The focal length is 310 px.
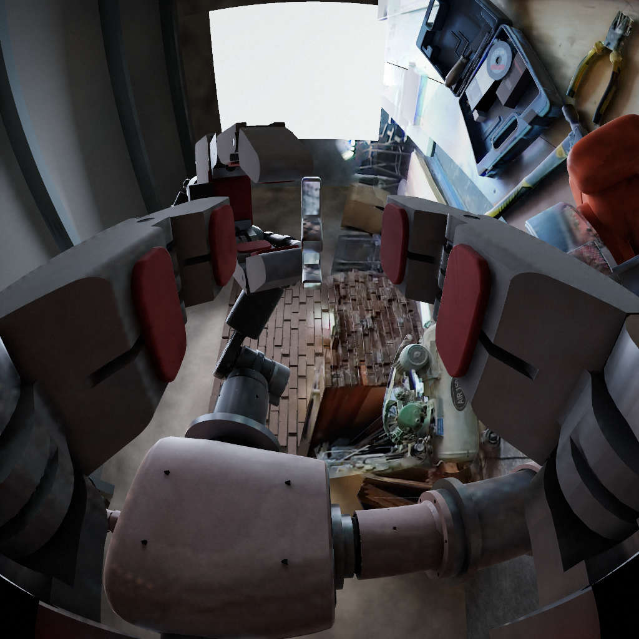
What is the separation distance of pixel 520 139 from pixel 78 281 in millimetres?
612

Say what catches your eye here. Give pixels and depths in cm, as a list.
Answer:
- pliers [599,113]: 23.1 cm
- brown handled chisel [450,77]: 52.8 cm
- grey cutting disc [503,67]: 37.4 cm

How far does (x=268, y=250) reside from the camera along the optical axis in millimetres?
199

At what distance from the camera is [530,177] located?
41.1cm

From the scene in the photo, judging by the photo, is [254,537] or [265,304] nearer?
[254,537]

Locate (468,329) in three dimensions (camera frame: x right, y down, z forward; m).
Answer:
(0.032, 0.002, 0.062)

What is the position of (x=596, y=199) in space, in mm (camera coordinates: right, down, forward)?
(195, -84, 148)

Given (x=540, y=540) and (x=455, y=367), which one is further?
(x=455, y=367)

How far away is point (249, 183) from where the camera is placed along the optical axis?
0.30 m

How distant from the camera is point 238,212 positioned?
0.31m

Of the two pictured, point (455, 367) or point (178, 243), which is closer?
point (455, 367)

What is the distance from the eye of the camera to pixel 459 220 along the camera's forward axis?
8.1 centimetres

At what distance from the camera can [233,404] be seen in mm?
516

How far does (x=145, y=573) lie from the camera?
21.2 centimetres

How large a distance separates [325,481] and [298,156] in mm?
340

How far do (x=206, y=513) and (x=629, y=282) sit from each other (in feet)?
1.36

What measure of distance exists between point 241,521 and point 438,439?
1.82 meters

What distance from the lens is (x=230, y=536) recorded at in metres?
0.27
